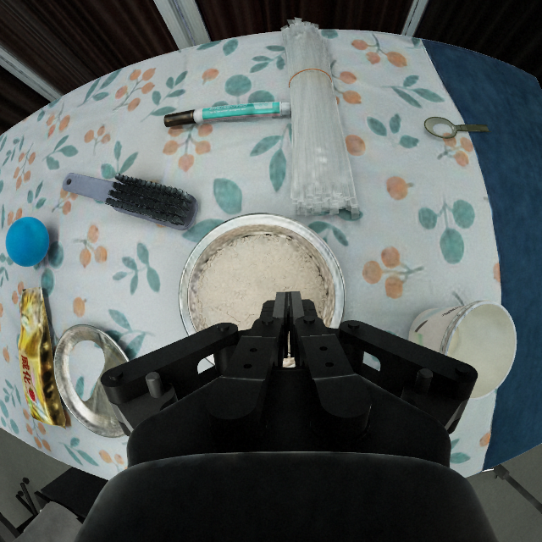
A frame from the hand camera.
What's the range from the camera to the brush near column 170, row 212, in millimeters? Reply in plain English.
The brush near column 170, row 212 is at a depth of 231 mm.
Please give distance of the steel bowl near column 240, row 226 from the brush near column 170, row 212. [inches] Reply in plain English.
The real-world distance between the steel bowl near column 240, row 226 and the brush near column 170, row 212 is approximately 3 in.
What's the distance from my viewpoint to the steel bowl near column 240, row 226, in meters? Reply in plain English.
Measured from the camera, the steel bowl near column 240, row 226 is 0.22 m away.
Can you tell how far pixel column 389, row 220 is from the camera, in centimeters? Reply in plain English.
The depth of pixel column 389, row 220 is 24 cm.
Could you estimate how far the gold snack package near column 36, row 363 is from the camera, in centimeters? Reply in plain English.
The range from the camera to the gold snack package near column 36, row 363 is 24 cm.
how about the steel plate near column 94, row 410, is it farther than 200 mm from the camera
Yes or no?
yes
